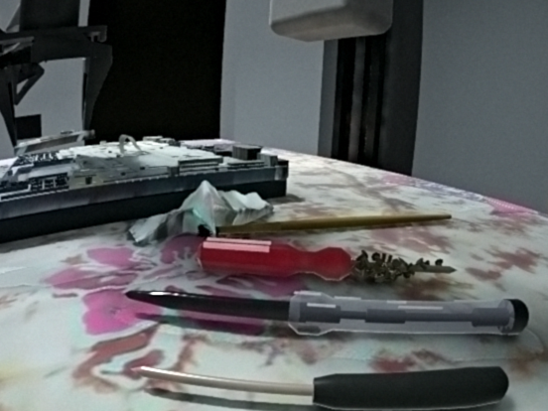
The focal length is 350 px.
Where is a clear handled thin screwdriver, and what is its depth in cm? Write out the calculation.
Location: (421, 318)
Edges: (325, 332), (326, 294)
Span in pixels = √((326 - 325)² + (332 - 294)²) = 38 px
Physical span ≈ 1.1 cm
Depth = focal length × physical span / span in pixels = 350 × 1.1 / 38 = 10.1 cm
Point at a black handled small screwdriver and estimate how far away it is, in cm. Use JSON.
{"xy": [361, 395], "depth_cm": 6.9}
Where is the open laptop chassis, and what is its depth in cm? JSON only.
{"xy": [160, 175], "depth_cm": 20.6}
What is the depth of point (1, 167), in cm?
33.1
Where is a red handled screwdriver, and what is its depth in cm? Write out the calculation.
Location: (289, 261)
Edges: (197, 252), (450, 273)
Span in pixels = √((450 - 197)² + (273 - 252)²) = 254 px
Physical span ≈ 10.3 cm
Depth = focal length × physical span / span in pixels = 350 × 10.3 / 254 = 14.2 cm
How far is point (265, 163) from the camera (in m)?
0.259
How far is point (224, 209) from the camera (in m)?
0.183
